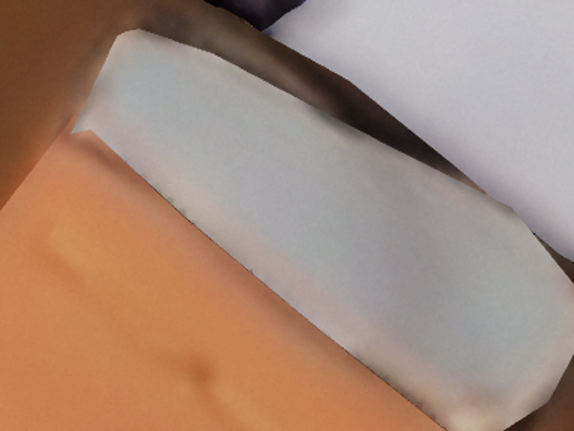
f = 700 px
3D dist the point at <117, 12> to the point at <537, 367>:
21.0 cm
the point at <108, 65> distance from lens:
28.5 cm
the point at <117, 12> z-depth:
28.8 cm
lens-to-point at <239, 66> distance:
28.1 cm
